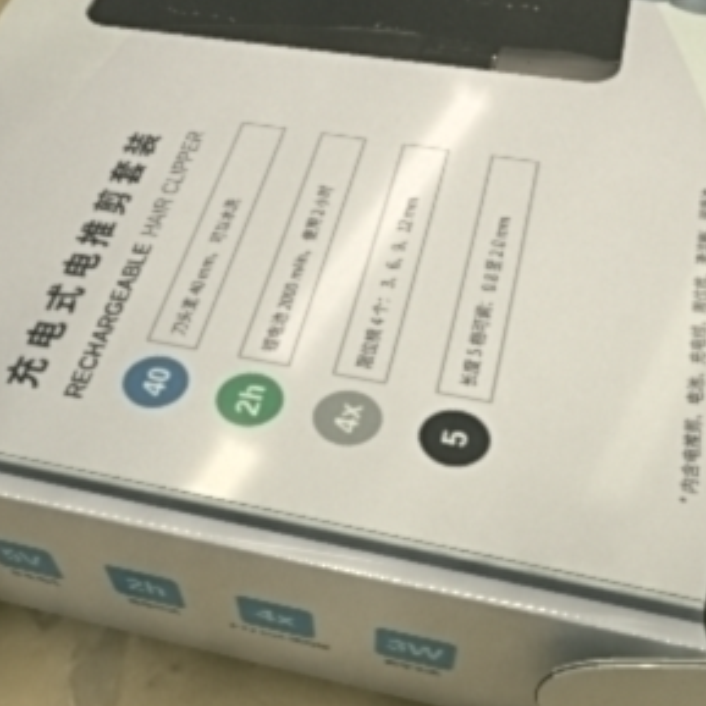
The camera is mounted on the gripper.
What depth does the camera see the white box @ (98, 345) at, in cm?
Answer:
About 22.2 centimetres from the camera.
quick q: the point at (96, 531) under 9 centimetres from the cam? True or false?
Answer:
false
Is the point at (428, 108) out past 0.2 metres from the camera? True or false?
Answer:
true
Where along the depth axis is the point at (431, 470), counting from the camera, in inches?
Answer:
Somewhere near 8.0 inches.
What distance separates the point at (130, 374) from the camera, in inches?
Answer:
The camera is 8.5 inches from the point at (130, 374).
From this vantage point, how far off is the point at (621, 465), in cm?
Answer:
Close to 20.4 centimetres.
